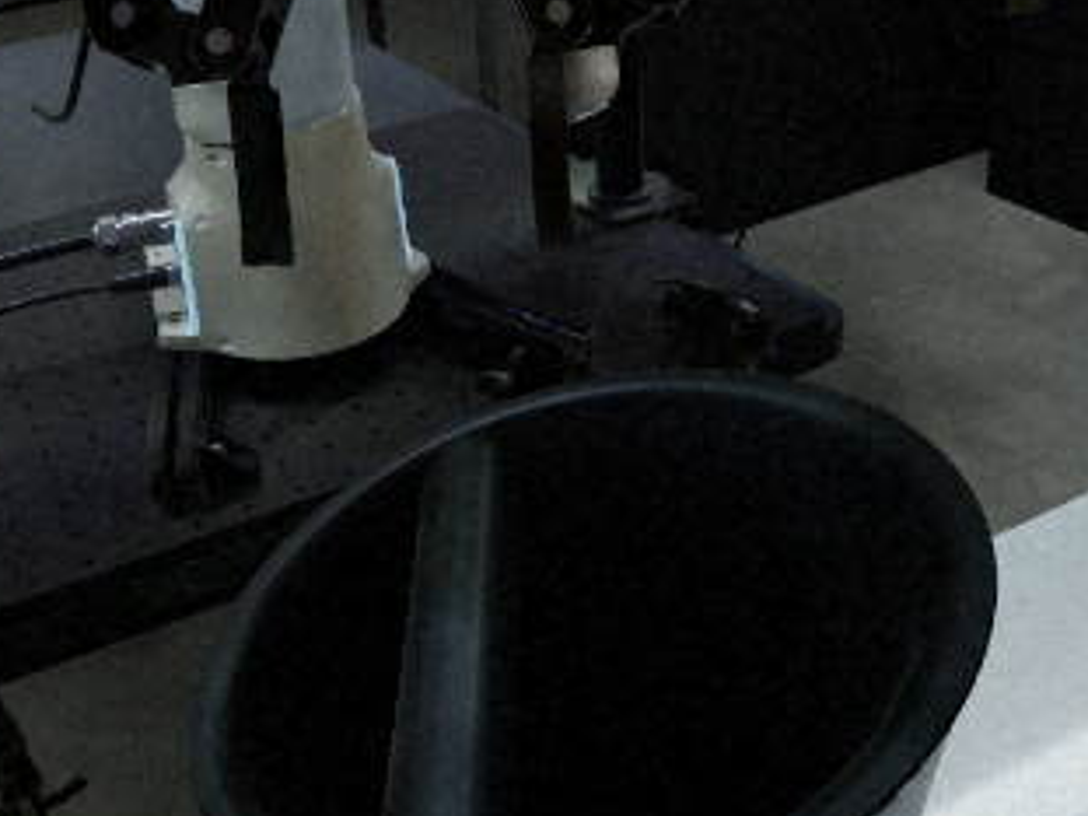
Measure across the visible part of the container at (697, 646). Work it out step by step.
True span ~ 17.2 cm
Edges: (210, 646), (989, 646)
Span in the image = 989 - 210 = 779 px
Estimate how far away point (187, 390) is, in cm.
80.5
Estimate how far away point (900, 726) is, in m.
0.235
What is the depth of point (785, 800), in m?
0.360
